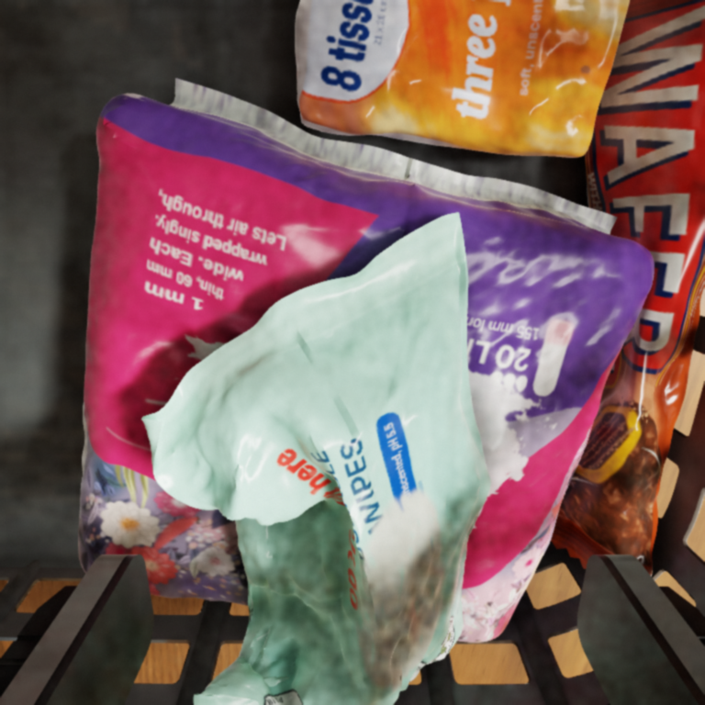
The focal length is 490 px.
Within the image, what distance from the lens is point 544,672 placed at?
14.5 cm

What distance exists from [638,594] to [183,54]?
17.0 cm

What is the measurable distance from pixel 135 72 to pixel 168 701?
7.13 inches

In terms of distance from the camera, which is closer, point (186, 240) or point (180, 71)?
point (186, 240)

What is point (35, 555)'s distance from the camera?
185mm

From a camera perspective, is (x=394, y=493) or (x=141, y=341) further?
(x=141, y=341)

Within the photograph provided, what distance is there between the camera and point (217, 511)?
0.395 feet

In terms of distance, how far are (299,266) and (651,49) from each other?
102 mm

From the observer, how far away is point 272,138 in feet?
0.378

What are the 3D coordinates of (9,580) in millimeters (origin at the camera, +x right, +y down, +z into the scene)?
(-123, 82, 175)

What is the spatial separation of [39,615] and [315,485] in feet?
0.166

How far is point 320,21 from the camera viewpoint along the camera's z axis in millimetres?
113

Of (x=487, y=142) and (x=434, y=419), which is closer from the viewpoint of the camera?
(x=434, y=419)

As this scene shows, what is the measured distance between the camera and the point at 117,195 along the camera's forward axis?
0.103 meters

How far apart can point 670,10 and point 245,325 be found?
12.7 cm

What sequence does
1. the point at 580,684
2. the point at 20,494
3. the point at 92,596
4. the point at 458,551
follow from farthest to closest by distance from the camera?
the point at 20,494 > the point at 580,684 > the point at 458,551 > the point at 92,596

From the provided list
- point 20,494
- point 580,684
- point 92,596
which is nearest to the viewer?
point 92,596

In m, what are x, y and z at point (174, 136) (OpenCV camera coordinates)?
(-0.037, -0.044, 0.101)

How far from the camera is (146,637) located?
9.5 cm

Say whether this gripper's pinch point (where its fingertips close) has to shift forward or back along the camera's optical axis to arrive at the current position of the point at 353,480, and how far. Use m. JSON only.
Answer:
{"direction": "back", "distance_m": 0.017}

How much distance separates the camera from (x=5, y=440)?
18.1 centimetres

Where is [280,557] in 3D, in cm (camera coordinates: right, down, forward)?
(-1.6, 4.5, 10.8)

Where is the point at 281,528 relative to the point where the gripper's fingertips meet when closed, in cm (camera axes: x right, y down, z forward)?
(-1.8, -0.6, 0.6)

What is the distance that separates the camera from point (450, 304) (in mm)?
98

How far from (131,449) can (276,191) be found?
68 mm

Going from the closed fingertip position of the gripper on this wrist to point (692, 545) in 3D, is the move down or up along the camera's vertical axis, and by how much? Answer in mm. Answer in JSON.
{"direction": "down", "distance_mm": 47}

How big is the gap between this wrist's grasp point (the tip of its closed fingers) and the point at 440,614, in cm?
2.2
